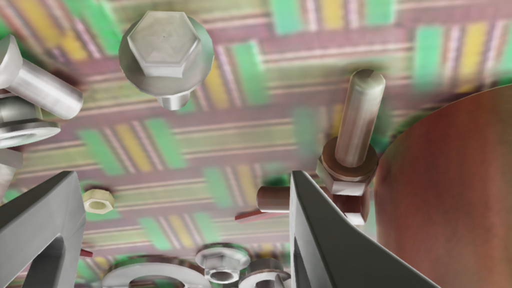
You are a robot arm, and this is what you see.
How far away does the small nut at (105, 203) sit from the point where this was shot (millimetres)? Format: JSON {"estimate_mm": 231}
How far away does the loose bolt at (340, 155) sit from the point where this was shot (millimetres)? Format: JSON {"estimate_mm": 191}
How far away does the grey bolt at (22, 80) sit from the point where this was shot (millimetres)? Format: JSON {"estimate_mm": 164}
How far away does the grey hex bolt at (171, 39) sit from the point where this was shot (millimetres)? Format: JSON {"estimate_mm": 143}
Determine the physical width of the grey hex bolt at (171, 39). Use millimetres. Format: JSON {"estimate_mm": 25}
